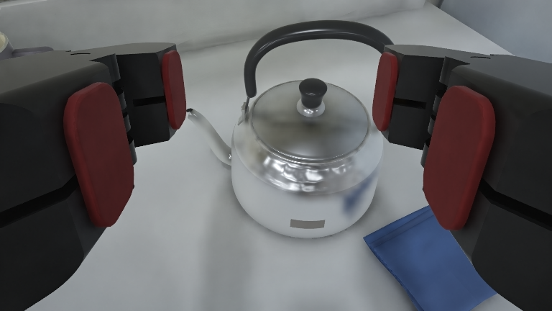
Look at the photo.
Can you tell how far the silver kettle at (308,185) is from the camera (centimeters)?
25.5 cm.
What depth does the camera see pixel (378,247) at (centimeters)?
29.2 cm.
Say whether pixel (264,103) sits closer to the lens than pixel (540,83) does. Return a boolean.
False
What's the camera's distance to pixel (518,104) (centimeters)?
5.7 cm.
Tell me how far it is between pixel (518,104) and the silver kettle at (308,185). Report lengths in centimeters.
20.1 cm.
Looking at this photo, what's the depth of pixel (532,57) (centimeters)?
52.9 cm.
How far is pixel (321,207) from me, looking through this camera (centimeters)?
26.6 cm.
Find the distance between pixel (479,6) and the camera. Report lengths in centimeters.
59.2 cm.
